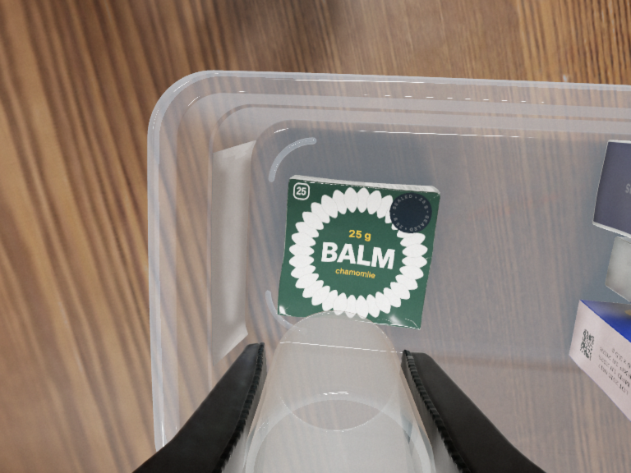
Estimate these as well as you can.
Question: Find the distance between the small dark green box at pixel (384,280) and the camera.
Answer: Around 21.0 centimetres.

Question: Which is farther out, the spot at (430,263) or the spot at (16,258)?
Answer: The spot at (16,258) is deeper.

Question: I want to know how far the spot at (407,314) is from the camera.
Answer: 21.3 centimetres from the camera.

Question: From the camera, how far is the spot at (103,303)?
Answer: Maybe 25.2 centimetres.

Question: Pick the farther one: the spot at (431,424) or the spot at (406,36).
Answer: The spot at (406,36), it's more distant.

